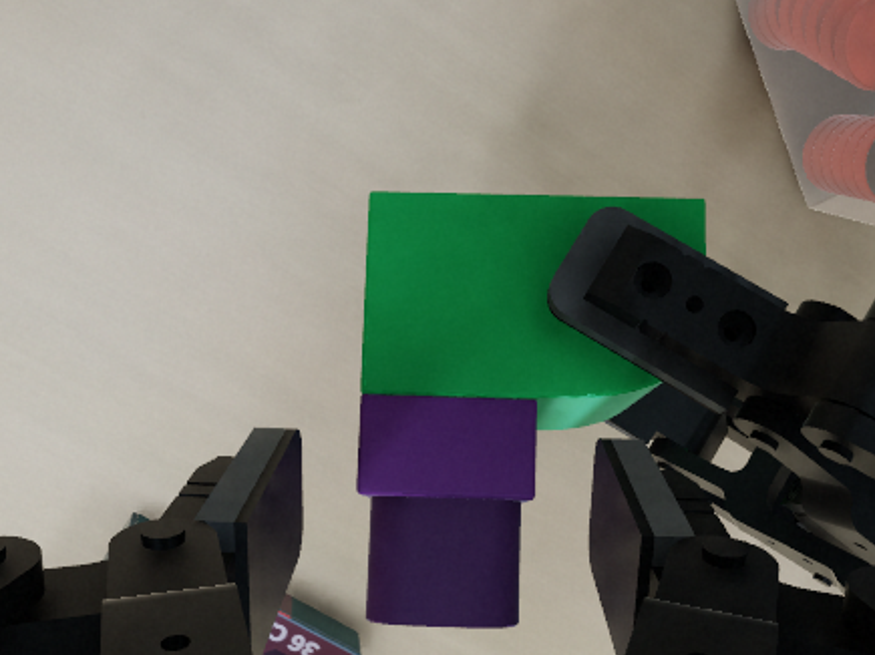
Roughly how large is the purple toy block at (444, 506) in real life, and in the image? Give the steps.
Actual size ≈ 4.0 cm
Opposite edges: (441, 626), (448, 396)
Size in pixels = √((448 − 441)² + (626 − 396)²) = 230 px
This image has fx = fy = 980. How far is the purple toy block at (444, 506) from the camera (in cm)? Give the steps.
Distance = focal length × actual size / size in pixels = 980 × 4.0 / 230 = 17.0 cm
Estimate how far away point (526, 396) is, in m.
0.18
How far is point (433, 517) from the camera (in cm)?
17.4
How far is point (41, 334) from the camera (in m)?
0.33
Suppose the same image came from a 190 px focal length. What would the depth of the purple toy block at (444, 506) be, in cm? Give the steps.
Distance = focal length × actual size / size in pixels = 190 × 4.0 / 230 = 3.3 cm
